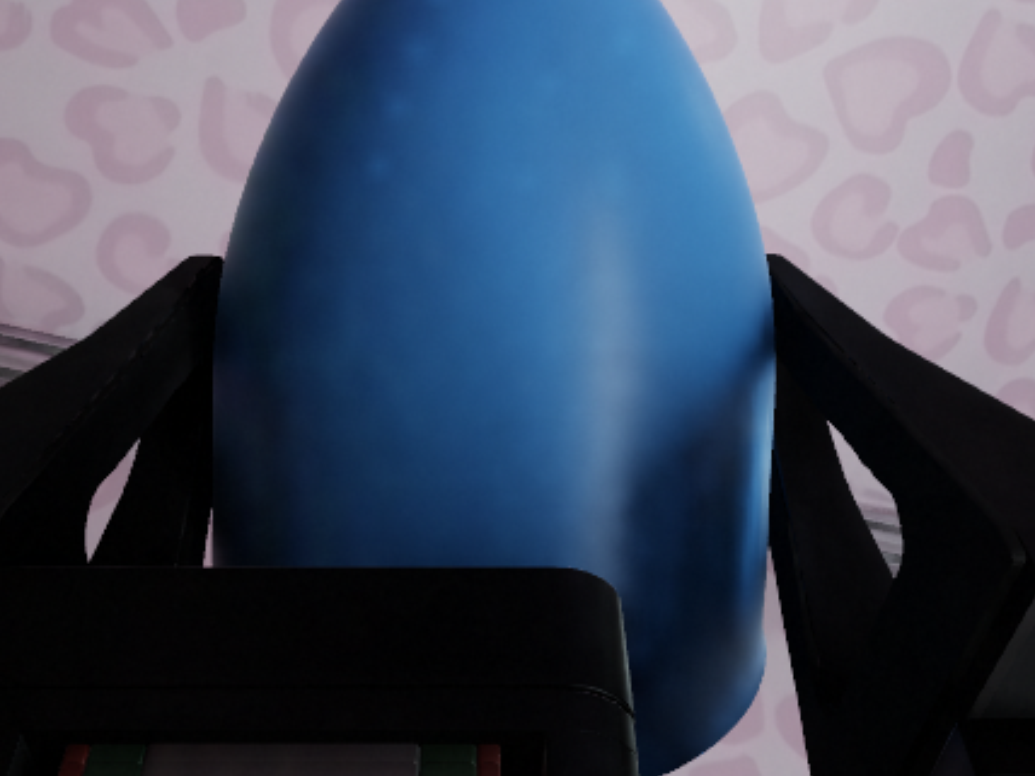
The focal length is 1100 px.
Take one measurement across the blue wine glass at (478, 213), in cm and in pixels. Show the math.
Physical size: about 6.5 cm
Edge pixels: (237, 205), (758, 223)
Apparent size = sqrt((758 - 237)^2 + (223 - 205)^2) = 521 px
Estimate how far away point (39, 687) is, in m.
0.079
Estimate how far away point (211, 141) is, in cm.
63.7
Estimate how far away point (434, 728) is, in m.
0.076
